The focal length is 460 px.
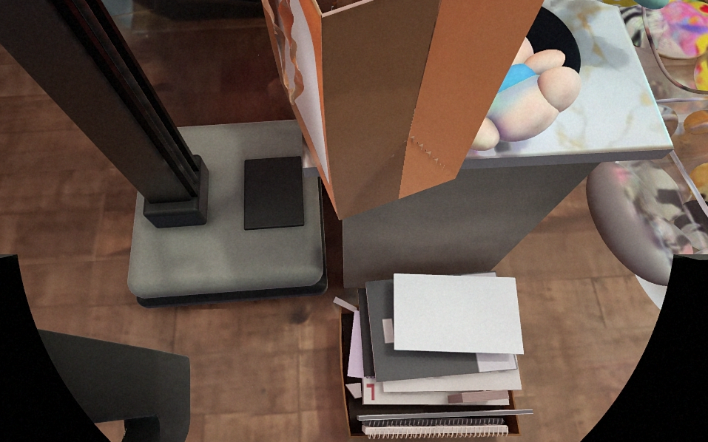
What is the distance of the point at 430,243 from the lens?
974mm

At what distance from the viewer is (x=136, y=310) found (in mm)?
1241

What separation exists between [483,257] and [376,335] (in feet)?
1.041

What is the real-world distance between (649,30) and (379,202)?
1.275 m

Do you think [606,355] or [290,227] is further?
[606,355]

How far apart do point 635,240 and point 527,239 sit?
0.277 meters

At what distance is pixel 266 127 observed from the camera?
124.4 cm

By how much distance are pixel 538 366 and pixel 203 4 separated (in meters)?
1.643

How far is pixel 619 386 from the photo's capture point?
118.9 cm

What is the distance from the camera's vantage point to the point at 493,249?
1.040m

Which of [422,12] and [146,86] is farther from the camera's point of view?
[146,86]

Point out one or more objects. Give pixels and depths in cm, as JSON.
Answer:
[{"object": "brownish-pink block", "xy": [452, 398], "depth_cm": 97.0}, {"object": "white spiral notebook", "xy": [477, 429], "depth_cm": 89.1}, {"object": "white rectangular slab", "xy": [492, 301], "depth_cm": 97.7}]

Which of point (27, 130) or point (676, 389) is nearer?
point (676, 389)

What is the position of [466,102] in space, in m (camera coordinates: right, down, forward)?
(0.100, -0.106, 0.410)

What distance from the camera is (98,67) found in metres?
0.660

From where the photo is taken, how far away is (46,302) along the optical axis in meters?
1.246

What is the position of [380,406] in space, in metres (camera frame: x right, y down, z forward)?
(0.063, 0.438, 1.089)

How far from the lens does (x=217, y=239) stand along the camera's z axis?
1116 mm
